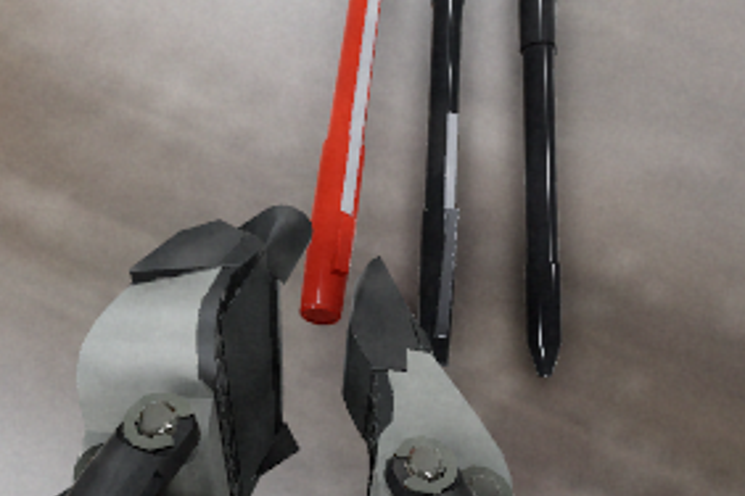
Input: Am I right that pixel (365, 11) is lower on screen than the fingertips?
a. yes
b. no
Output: b
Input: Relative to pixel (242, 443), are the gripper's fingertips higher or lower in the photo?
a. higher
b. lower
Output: a
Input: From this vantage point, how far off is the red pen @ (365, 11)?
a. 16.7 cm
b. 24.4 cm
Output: a
